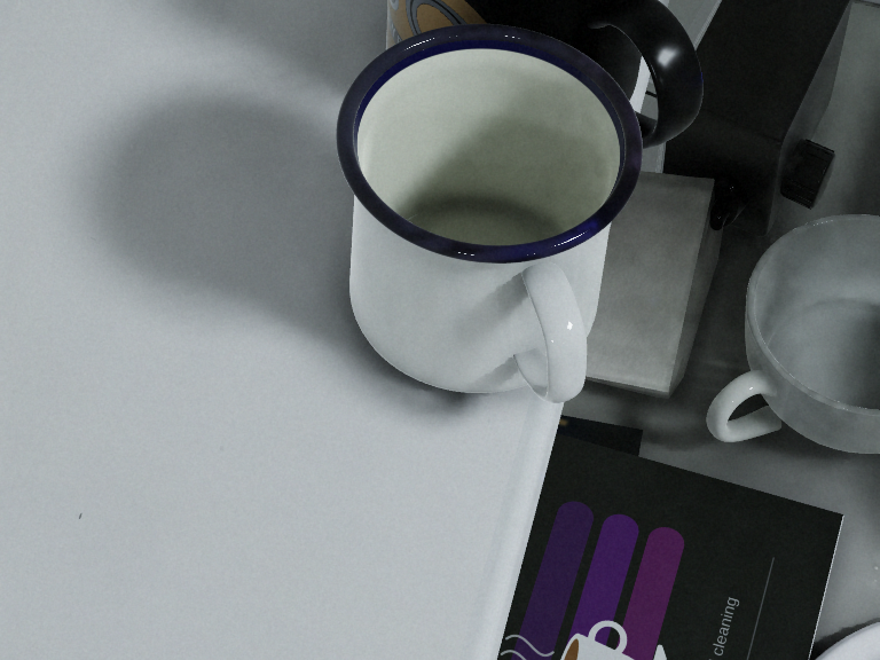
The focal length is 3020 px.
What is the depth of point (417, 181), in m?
0.986
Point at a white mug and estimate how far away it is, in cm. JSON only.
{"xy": [462, 262], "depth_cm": 90.3}
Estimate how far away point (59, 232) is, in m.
0.990
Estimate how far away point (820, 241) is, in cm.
119.9
